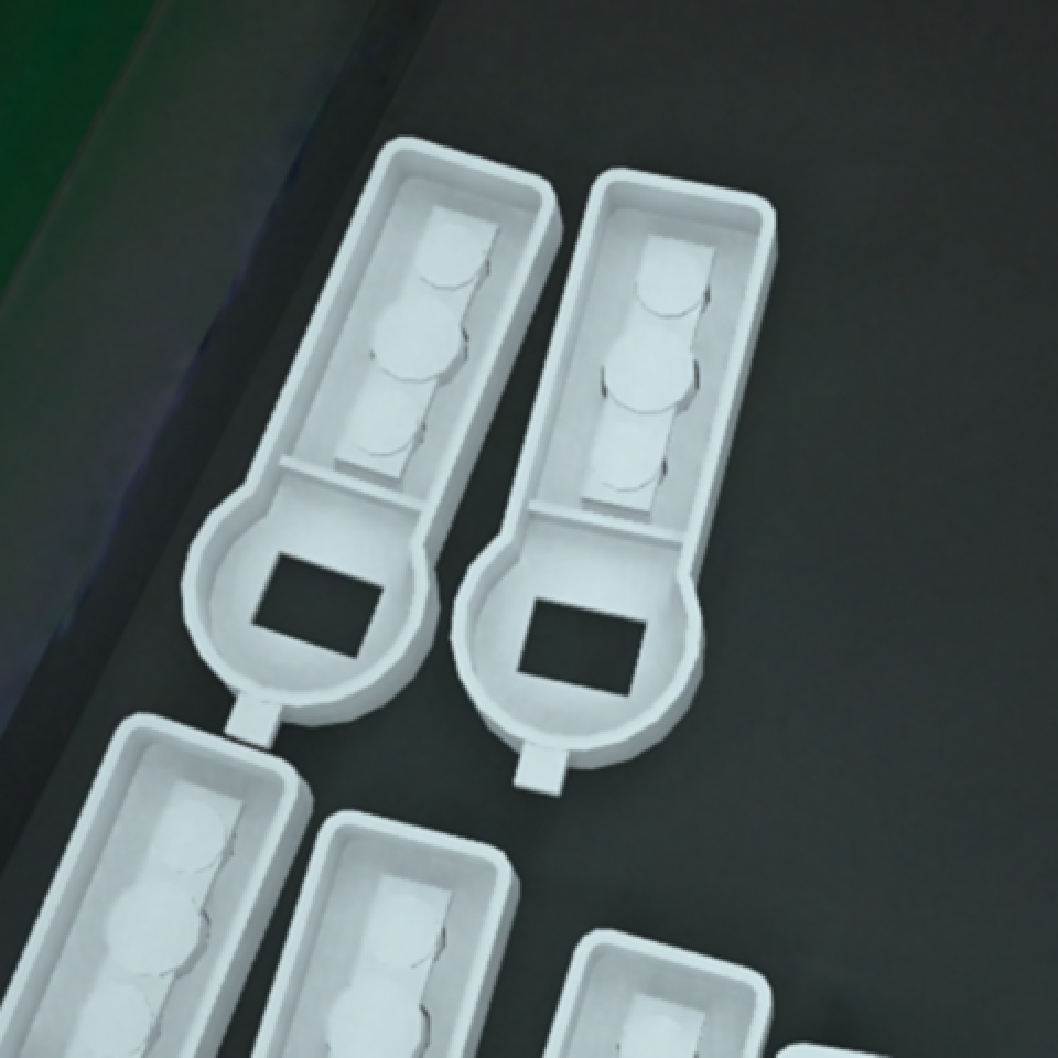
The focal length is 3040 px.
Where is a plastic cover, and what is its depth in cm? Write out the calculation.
Location: (353, 979)
Endpoints: (288, 928), (493, 985)
Span in the image = sqrt((493 - 288)^2 + (985 - 928)^2) = 213 px
True span: about 1.8 cm
Depth = focal length * true span / span in the image = 3040 * 1.8 / 213 = 25.7 cm
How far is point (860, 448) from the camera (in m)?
0.278
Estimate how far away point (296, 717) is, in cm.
26.9
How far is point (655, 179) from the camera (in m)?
0.277
